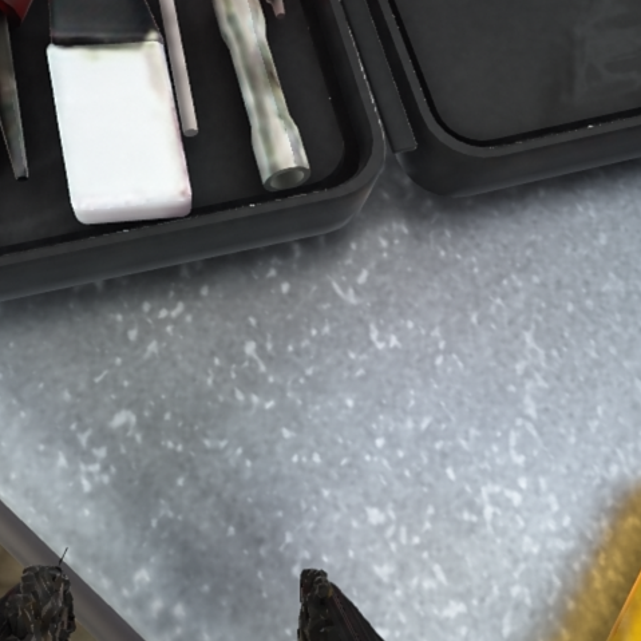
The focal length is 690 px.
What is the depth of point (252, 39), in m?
0.22
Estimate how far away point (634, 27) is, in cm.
24.2
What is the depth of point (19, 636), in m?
0.07
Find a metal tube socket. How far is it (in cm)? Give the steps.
Location: (248, 55)
Opposite edges: (240, 88), (278, 78)
Size in pixels = √((278 - 240)² + (88 - 78)²) = 39 px
True size ≈ 1.2 cm
Depth = focal length × true size / size in pixels = 690 × 1.2 / 39 = 21.2 cm
